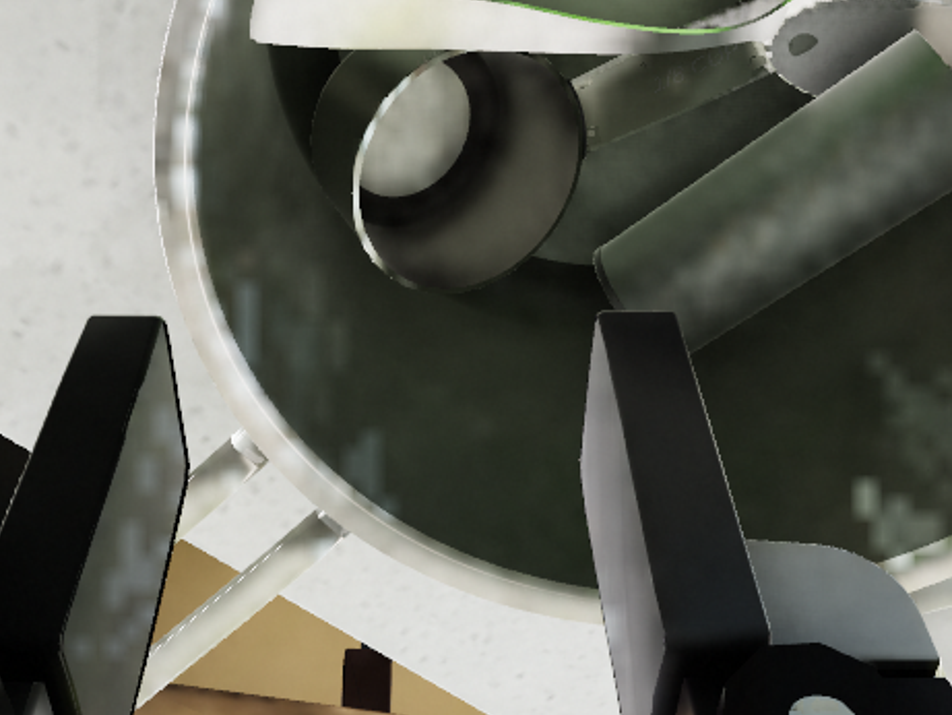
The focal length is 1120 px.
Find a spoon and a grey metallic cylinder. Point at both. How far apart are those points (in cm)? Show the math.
Spoon: pixel (849, 36), depth ≈ 24.3 cm
Grey metallic cylinder: pixel (752, 249), depth ≈ 23.3 cm
Offset in the image plane ≈ 5.2 cm
Depth offset = 24.3 - 23.3 = 1.0 cm
Straight-line distance = sqrt(offset in the image plane^2 + depth offset^2) = sqrt(5.2^2 + 1.0^2) = 5.3 cm
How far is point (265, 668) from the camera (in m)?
1.710
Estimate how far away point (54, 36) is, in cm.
25.3
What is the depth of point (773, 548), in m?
0.083
